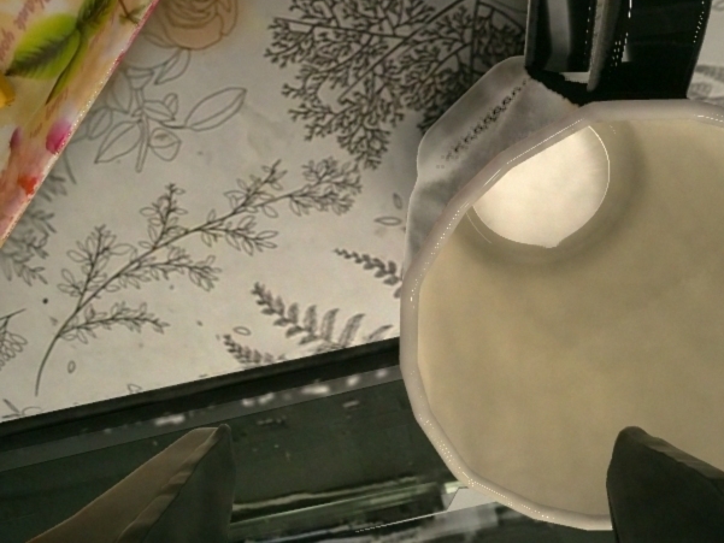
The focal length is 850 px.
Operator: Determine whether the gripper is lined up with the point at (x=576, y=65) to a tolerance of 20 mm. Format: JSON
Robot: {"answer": false}
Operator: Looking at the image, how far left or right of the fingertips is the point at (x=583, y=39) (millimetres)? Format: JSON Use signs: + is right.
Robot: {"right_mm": 44}
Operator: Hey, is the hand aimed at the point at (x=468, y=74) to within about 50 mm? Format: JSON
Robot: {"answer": true}
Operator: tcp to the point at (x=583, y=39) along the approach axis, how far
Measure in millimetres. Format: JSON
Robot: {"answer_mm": 124}
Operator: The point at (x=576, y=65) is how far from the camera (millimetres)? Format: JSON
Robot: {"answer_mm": 218}
